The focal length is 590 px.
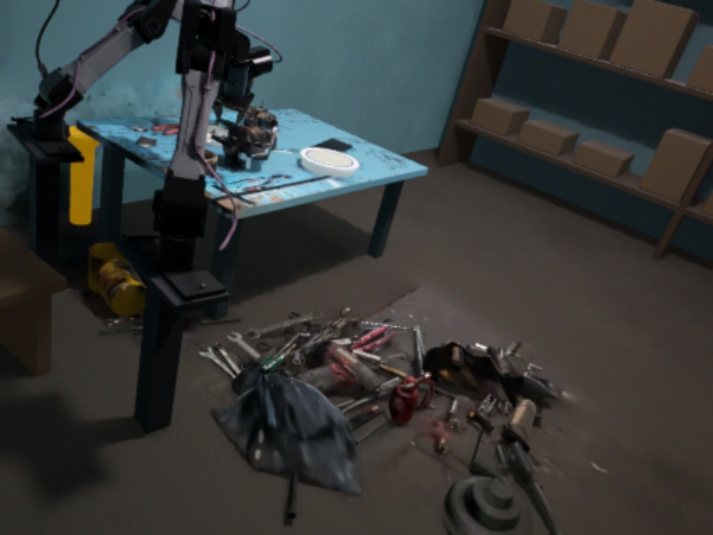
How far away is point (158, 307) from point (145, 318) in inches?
2.43

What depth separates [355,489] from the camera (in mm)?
1146

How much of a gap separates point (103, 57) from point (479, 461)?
4.071 ft

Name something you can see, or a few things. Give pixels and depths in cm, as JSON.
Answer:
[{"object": "stained yellow container", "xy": [113, 284], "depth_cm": 142.0}, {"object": "dark blue rag", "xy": [269, 408], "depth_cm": 119.2}]

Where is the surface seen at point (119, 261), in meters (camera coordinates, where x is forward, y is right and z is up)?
(1.484, -0.599, 0.016)

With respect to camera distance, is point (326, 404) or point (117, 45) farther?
point (117, 45)

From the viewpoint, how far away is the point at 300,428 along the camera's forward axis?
3.872 ft

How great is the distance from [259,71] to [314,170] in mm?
311

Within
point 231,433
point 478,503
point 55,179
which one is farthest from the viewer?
point 55,179

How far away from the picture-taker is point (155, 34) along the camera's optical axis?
1383 mm

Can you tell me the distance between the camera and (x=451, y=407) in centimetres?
143.1

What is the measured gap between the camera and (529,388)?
1521 mm

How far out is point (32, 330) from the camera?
3.847ft

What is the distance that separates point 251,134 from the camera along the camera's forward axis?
1515 millimetres

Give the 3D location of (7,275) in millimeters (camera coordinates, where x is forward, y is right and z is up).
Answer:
(1107, -656, -14)

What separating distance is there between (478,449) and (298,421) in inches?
16.61

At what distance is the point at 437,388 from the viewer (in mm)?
1482

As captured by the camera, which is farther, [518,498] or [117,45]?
[117,45]
